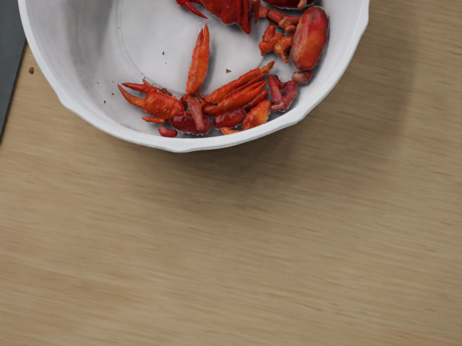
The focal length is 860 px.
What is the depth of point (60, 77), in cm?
55.3
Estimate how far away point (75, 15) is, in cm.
64.5
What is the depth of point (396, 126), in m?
0.65
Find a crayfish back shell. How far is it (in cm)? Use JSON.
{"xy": [303, 44], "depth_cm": 62.2}
